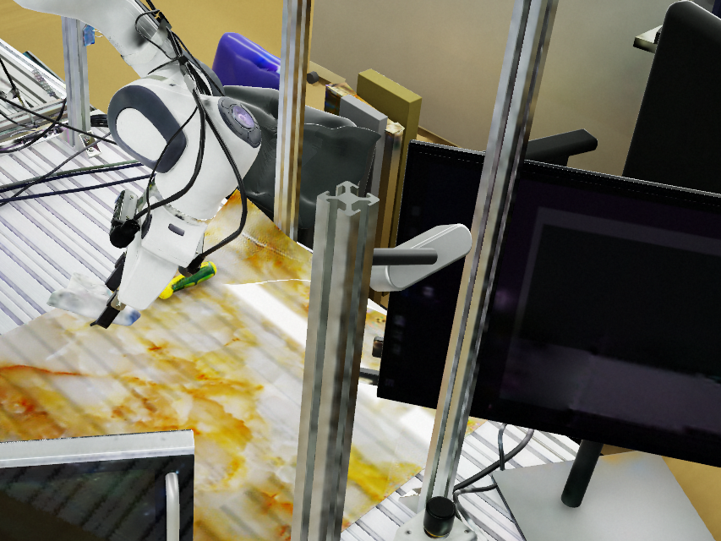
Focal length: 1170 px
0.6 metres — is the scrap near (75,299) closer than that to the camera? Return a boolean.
False
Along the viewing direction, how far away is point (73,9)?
1.42 metres
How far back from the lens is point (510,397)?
1.42 metres
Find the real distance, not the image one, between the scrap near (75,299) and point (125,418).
0.21 metres
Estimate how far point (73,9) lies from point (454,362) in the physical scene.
0.63 metres
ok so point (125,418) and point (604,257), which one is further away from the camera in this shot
Point (125,418)
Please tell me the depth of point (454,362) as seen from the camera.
1.36 metres
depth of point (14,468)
1.19 metres
